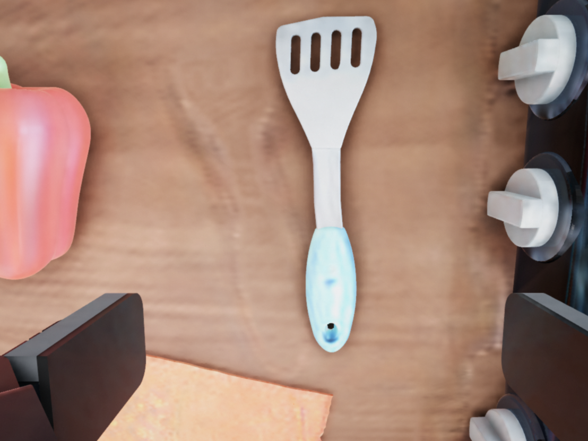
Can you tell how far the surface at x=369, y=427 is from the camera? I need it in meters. Around 0.184 m.
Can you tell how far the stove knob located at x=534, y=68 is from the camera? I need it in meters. Around 0.134 m.
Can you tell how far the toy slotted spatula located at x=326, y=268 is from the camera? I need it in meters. Around 0.160 m.
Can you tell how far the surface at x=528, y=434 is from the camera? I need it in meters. Around 0.155 m.
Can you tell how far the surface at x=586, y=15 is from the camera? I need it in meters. Around 0.128 m.
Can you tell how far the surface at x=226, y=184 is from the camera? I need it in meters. Around 0.170 m.
